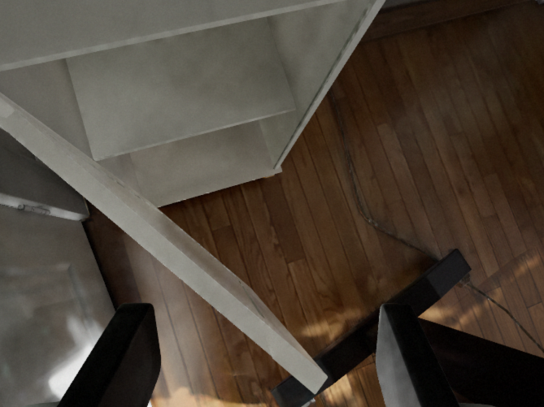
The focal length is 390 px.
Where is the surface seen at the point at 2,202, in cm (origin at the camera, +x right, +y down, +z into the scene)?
(-46.7, -0.2, 69.3)

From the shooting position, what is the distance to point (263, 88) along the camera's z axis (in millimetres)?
675

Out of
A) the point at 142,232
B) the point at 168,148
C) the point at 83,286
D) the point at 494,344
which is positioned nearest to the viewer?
the point at 142,232

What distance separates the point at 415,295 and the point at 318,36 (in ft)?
2.55

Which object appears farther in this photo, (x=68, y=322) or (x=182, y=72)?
(x=68, y=322)

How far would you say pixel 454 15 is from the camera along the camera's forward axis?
1293 millimetres

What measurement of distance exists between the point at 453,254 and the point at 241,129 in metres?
0.69

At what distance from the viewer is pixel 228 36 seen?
0.68 metres

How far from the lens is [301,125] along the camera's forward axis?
0.68 m

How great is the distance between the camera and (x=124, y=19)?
0.28 metres

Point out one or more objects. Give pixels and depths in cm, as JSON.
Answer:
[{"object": "white cabinet door", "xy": [270, 333], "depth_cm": 27.7}]

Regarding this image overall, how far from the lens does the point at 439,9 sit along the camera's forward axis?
128.4 cm

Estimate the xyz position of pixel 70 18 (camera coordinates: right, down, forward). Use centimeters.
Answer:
(-14.1, -13.0, 27.6)

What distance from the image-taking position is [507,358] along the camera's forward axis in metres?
0.58

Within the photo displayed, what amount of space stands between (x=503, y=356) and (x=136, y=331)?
66.3 centimetres

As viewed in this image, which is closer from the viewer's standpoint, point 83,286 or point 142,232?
point 142,232

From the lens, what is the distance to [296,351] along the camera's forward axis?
278 millimetres

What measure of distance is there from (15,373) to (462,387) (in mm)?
637
